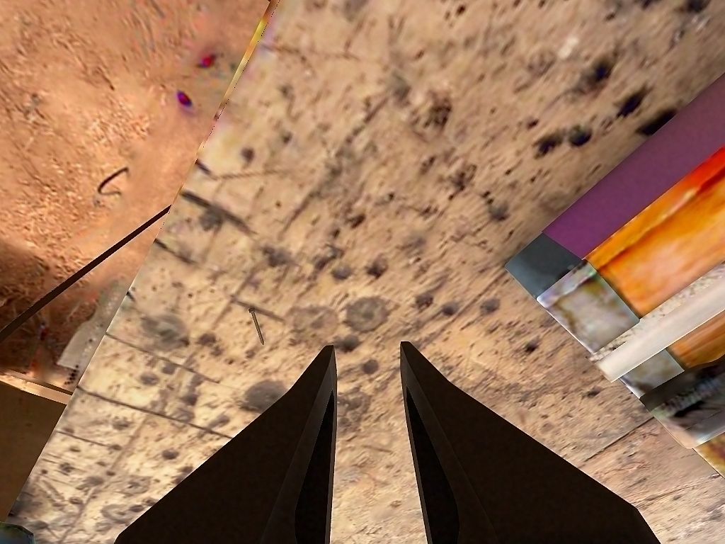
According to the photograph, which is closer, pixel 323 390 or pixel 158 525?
pixel 158 525

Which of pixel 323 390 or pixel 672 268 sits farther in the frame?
pixel 672 268

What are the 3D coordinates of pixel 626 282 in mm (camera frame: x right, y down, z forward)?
(109, 4, 139)

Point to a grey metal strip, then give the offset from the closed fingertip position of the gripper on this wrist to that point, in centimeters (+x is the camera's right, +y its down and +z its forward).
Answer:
(619, 354), offset (11.2, 0.7, 3.2)

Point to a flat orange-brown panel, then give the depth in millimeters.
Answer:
[637, 210], 126 millimeters

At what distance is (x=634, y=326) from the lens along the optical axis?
0.149 meters

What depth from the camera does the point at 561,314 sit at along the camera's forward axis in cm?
14.3

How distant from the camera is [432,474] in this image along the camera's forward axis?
90 mm

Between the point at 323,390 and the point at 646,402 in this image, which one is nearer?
the point at 323,390

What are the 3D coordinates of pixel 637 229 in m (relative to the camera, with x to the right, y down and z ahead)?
(0.104, -0.016, 0.127)

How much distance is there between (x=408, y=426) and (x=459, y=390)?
37mm

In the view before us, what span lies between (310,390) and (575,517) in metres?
0.054

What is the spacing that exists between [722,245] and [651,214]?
1.52 inches

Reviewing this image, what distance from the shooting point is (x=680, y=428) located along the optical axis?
0.497 feet

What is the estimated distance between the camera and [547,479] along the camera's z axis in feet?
0.157

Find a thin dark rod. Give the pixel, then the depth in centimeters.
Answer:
[97, 261], 35.7 centimeters

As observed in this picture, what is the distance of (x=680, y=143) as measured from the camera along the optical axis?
0.128m

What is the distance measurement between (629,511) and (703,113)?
156 millimetres

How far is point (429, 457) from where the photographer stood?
9.3 cm

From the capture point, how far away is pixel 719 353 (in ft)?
0.537
